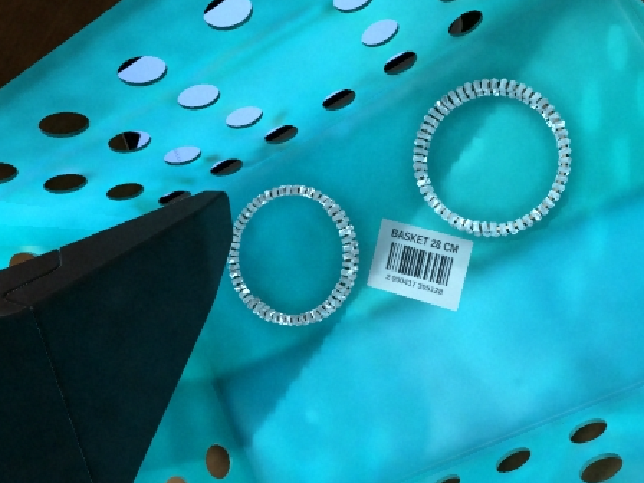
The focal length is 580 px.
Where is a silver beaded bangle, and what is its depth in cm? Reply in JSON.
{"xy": [342, 222], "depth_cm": 25.4}
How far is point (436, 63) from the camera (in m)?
0.256
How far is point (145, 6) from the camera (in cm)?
16.6
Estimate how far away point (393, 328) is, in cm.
25.9
